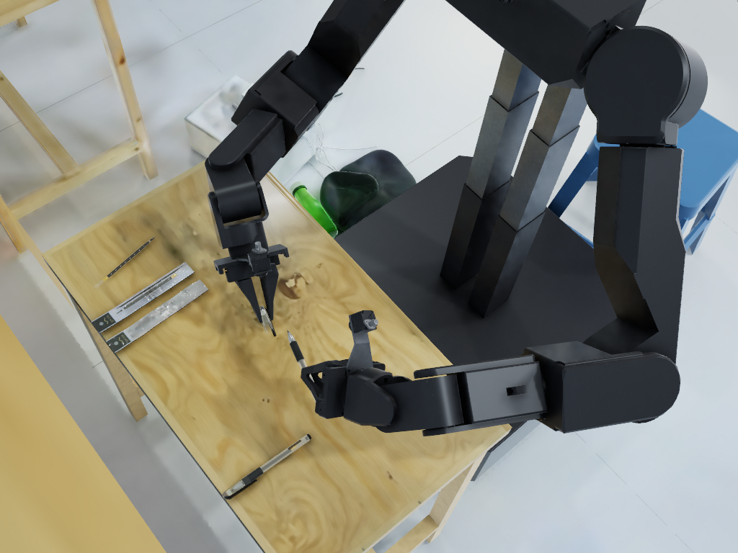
Operator: Can you estimate how far the empty refill packet located at (138, 332) is from the clear pen located at (272, 461)? Tell me briefly.
Robot: 0.30 metres or so.
Operator: What is the depth separation between the clear pen located at (272, 461) and the point at (8, 141), the farther of the two? Tell me briefly.
Robot: About 1.14 metres.
Operator: If I'm looking through this camera, how far away is the empty refill packet located at (138, 332)? Tell me briefly.
Robot: Approximately 1.26 metres.
Operator: Give me the direct distance from the point at (553, 214) to the point at (52, 52). Tell me briefly.
Robot: About 1.58 metres, straight-line.
